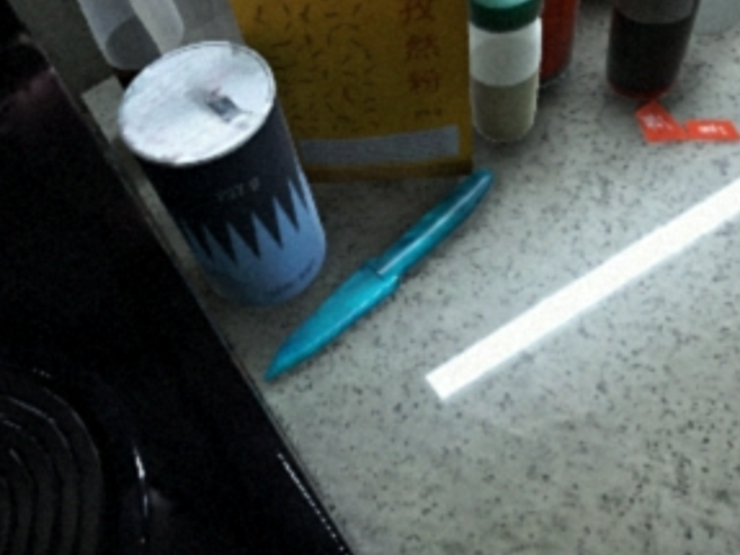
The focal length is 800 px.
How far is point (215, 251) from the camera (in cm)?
44.1
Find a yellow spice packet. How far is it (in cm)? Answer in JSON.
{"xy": [375, 37], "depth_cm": 41.8}
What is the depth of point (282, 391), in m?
0.455
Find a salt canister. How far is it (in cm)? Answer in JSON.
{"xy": [243, 202], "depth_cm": 40.6}
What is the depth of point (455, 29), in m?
0.414
